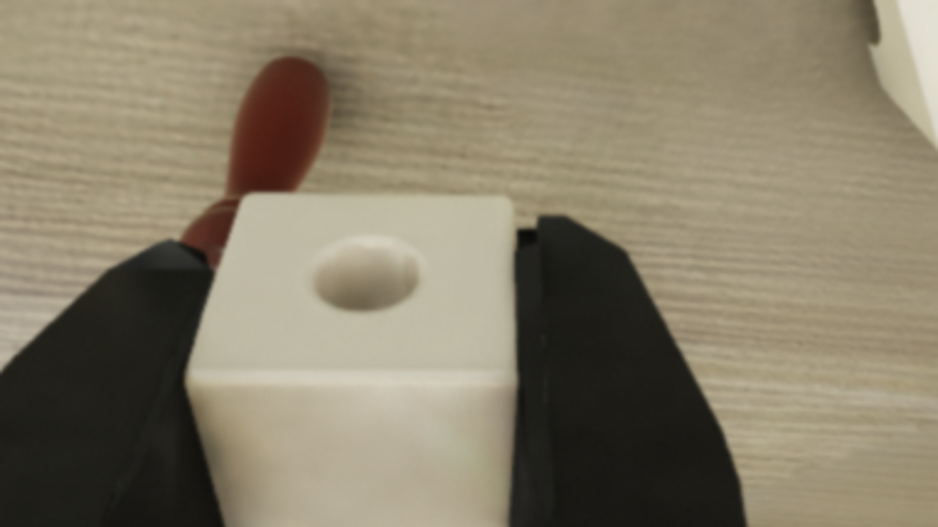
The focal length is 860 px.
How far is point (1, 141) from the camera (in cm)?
20.0
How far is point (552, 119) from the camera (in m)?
0.196
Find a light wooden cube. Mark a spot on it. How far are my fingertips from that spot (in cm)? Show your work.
Where the fingertips would meet: at (377, 325), depth: about 9.9 cm
Light wooden cube: at (301, 355), depth: about 7.6 cm
Forward = object depth - fingertip depth = 7.6 - 9.9 = -2.3 cm
Right of the fingertips: about -0.5 cm
Down from the fingertips: about 0.1 cm
Straight-line distance = sqrt(forward^2 + right^2 + down^2) = sqrt((-2.3)^2 + (-0.5)^2 + 0.1^2) = 2.4 cm
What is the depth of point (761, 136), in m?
0.198
